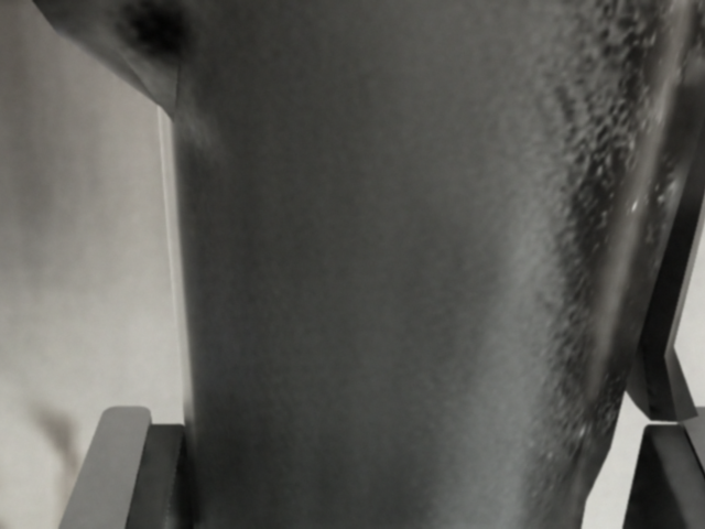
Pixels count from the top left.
the point at (485, 336) depth (from camera)	64 mm.
the point at (597, 268) depth (from camera)	66 mm.
the point at (662, 368) distance from the point at (142, 494)	44 mm.
